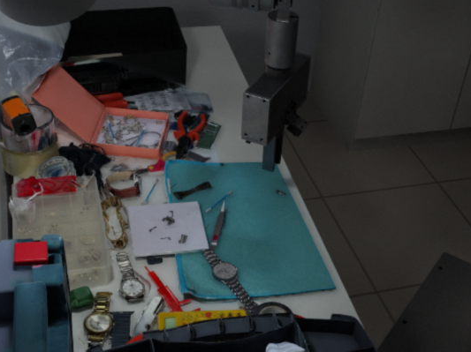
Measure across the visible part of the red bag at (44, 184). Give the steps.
Physical size ~ 8.8 cm
Edges: (15, 187), (71, 182)
Apparent size = sqrt((71 - 15)**2 + (187 - 182)**2) = 56 px
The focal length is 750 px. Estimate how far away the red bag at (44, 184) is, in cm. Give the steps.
Distance from the camera = focal length * physical size / apparent size = 750 * 8.8 / 56 = 117.9 cm
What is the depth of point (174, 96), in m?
1.549
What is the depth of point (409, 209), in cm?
254.1
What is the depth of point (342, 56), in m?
2.737
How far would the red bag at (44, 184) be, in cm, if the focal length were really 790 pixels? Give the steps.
Distance from the camera = focal length * physical size / apparent size = 790 * 8.8 / 56 = 124.1 cm
